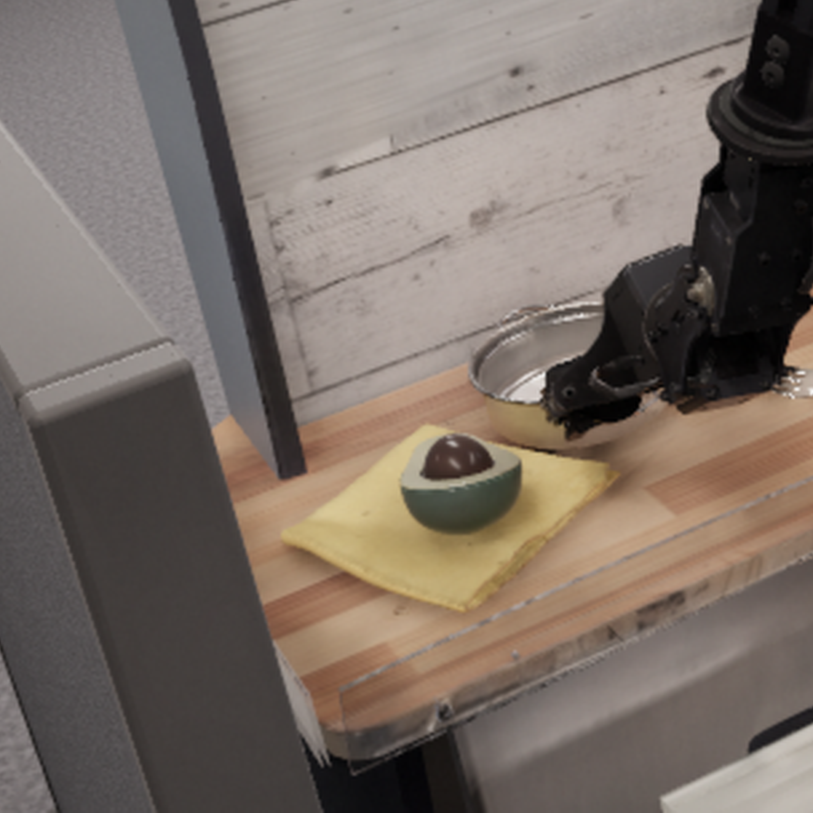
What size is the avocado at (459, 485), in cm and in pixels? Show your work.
Actual size: about 4.3 cm
Edge pixels: (441, 532), (479, 438)
Size in pixels = sqrt((479 - 441)^2 + (532 - 438)^2) = 101 px
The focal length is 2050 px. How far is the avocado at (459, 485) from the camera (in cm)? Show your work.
Distance from the camera = focal length * actual size / size in pixels = 2050 * 4.3 / 101 = 87.3 cm
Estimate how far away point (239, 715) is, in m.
0.568
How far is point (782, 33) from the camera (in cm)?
66.3
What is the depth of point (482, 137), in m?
1.003
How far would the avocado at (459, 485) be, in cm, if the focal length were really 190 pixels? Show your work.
Distance from the camera = focal length * actual size / size in pixels = 190 * 4.3 / 101 = 8.1 cm
